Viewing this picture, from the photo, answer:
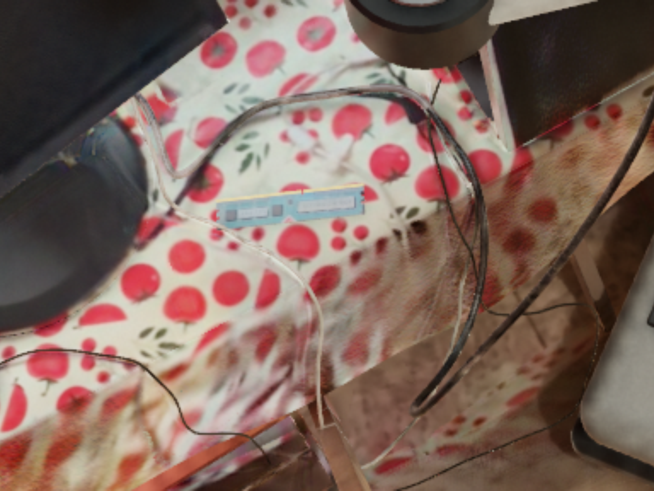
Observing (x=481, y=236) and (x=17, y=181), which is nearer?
(x=17, y=181)

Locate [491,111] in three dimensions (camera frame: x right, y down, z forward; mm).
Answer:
(144, -117, 1657)

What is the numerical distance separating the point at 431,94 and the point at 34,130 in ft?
1.250

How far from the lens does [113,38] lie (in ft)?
4.804

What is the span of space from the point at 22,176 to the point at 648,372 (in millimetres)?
901

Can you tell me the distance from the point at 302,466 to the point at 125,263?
1.203 feet

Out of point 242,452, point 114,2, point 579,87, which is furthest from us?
point 242,452

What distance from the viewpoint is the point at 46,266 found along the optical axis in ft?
5.505

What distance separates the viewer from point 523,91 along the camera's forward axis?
1.555 metres

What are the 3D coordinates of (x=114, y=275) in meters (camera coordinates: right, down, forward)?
(-0.187, 0.026, 1.675)

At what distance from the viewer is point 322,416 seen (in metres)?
1.907

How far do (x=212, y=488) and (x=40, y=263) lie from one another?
0.382m

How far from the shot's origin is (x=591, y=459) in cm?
224.3

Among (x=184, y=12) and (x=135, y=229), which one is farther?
(x=135, y=229)

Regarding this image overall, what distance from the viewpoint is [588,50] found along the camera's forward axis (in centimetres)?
154.7

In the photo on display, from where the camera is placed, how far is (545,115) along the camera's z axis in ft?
5.306

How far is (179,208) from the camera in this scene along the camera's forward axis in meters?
1.645
